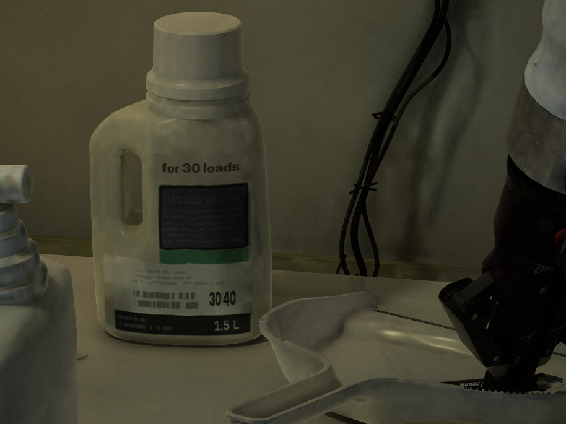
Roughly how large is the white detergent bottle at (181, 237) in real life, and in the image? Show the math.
Physical span ~ 16.2 cm
Edge pixels: (177, 118), (185, 344)
Span in the image = sqrt((185 - 177)**2 + (344 - 118)**2) = 226 px
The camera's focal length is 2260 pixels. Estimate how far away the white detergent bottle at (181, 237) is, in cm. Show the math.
Depth = focal length * physical span / span in the image = 2260 * 16.2 / 226 = 162.0 cm
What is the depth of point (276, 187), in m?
1.818
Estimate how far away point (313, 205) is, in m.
1.817
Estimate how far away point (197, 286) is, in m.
1.557
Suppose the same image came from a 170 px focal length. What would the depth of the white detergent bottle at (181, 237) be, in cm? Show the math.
Depth = focal length * physical span / span in the image = 170 * 16.2 / 226 = 12.2 cm
